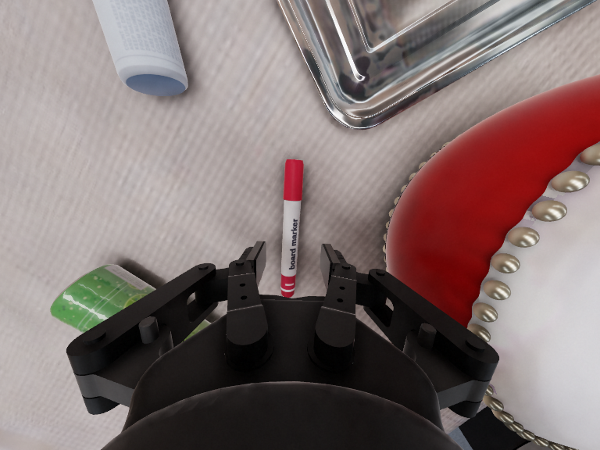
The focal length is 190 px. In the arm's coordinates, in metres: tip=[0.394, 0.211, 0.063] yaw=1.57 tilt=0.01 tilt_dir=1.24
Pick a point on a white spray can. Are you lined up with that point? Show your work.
White spray can: pixel (141, 36)
Where the gripper would land: (293, 240)
Offset right in the picture: about -0.102 m
Offset up in the picture: about 0.143 m
Picture right, in the arm's axes = (cos(yaw), sin(yaw)) = (cos(1.57), sin(1.57)) = (0.001, 1.000)
Picture up, in the arm's axes = (-sin(yaw), cos(yaw)) = (-1.000, 0.001)
Move = offset right * picture right + offset up * picture up = -0.102 * (0.001, 1.000) + 0.143 * (-1.000, 0.001) = (-0.143, -0.102) m
New position = tip + move = (0.394, 0.211) + (-0.143, -0.102) = (0.251, 0.109) m
Distance to move = sqrt((-0.143)^2 + (-0.102)^2) = 0.176 m
Lined up (within 0.02 m)? 0.176 >= 0.02, so no
